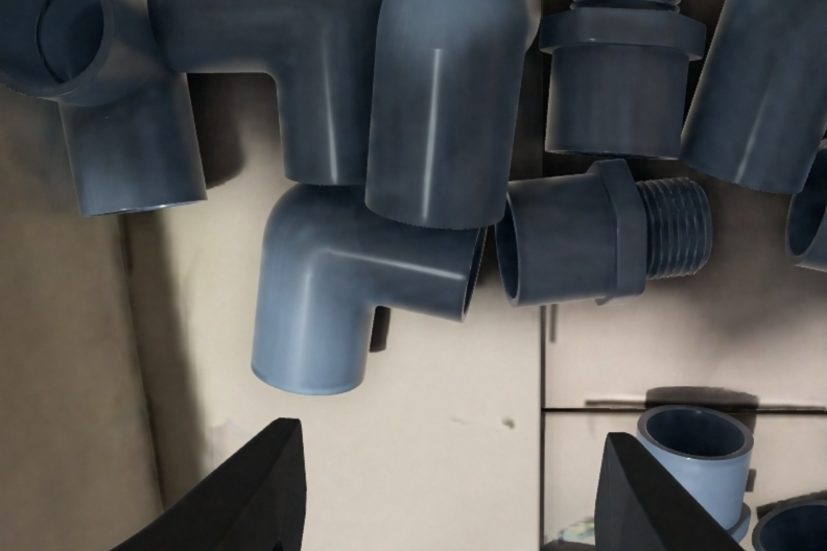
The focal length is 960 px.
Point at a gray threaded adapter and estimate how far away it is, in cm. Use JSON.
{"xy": [635, 8], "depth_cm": 17.4}
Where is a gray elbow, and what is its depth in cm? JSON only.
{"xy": [111, 78], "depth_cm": 17.1}
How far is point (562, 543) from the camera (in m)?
0.249
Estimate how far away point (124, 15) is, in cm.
16.7
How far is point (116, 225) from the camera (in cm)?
22.6
